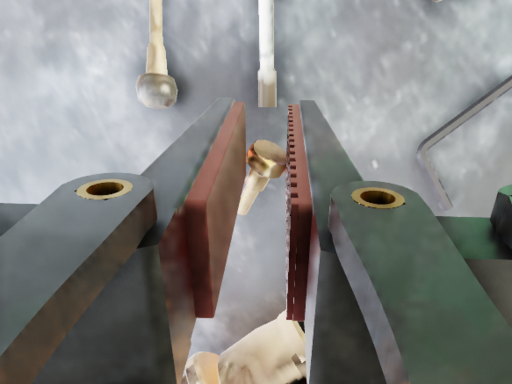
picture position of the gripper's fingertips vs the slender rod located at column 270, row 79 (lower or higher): Lower
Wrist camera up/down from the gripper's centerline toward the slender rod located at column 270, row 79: Up
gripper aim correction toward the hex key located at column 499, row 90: 77 mm right, 9 mm up
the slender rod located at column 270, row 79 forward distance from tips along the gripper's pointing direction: 25 mm
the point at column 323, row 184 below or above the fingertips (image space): Below
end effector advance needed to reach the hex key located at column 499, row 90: 29 mm
